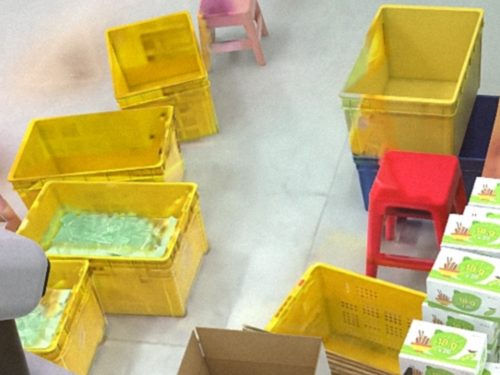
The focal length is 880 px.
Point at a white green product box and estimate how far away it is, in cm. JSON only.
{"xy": [447, 362], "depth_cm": 156.0}
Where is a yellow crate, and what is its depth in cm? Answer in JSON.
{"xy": [426, 100], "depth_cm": 281.9}
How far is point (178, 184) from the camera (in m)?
3.153
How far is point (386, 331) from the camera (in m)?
2.680
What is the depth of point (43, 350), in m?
2.663
